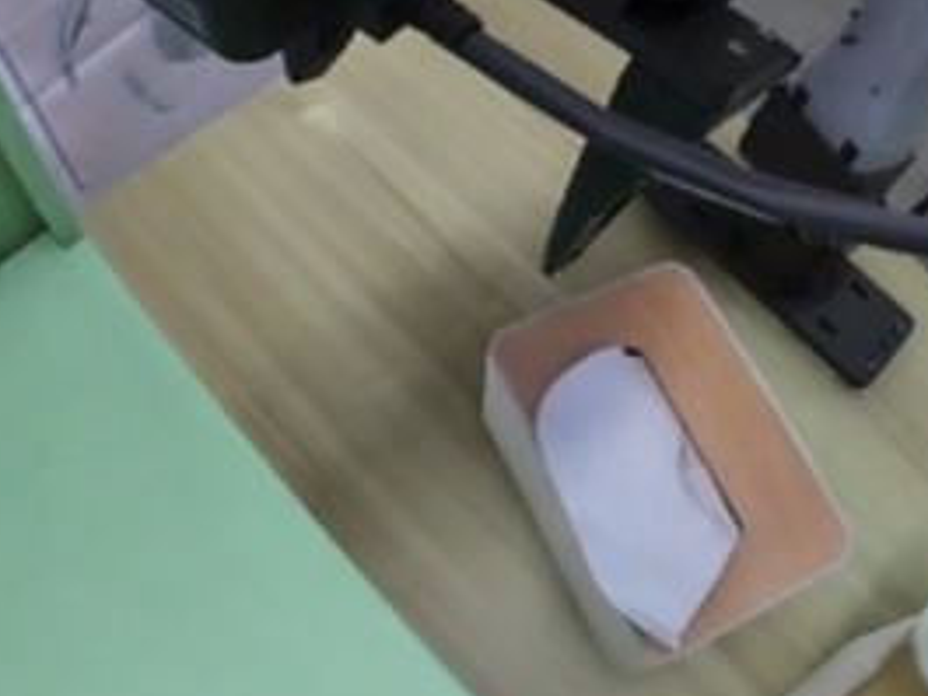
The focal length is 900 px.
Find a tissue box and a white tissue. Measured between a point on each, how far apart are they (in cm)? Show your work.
Tissue box: at (569, 554), depth ≈ 43.9 cm
White tissue: at (649, 568), depth ≈ 37.2 cm
Difference across the image ≈ 2.6 cm
Depth difference = 43.9 − 37.2 = 6.7 cm
Distance = √(difference across the image² + depth difference²) = √(2.6² + 6.7²) = 7.2 cm
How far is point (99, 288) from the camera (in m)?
0.237
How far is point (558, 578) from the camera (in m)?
0.472
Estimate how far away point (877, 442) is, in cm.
50.6
